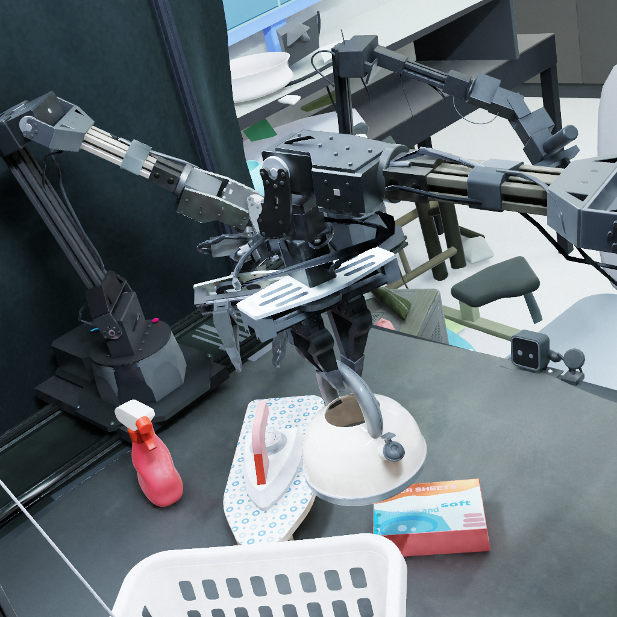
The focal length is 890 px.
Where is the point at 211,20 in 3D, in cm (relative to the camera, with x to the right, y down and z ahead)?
(-17.4, -51.4, 158.2)

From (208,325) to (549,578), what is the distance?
0.81 metres

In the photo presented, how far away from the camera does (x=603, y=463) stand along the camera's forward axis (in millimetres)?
1018

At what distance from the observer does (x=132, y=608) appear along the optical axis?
840 millimetres

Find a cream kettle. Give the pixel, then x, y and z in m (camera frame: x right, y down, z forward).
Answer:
(358,467), at (0.047, 0.149, 0.831)

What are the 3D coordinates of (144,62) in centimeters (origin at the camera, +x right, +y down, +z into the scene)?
(-26.0, -39.0, 140.6)

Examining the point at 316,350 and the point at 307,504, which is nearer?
the point at 316,350

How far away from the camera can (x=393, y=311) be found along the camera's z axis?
71.14 inches

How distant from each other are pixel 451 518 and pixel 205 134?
81.3cm

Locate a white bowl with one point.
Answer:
(258,78)

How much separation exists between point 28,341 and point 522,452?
2.629 feet

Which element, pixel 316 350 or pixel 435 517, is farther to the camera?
pixel 435 517

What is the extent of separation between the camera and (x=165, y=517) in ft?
3.64

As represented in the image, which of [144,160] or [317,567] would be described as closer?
[317,567]

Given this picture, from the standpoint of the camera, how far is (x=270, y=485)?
1.02 metres

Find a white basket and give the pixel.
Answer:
(219, 565)

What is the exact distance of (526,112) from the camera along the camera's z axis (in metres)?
1.39

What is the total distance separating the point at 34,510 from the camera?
1.19m

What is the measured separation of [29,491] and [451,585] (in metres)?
0.60

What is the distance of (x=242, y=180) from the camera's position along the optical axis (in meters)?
1.69
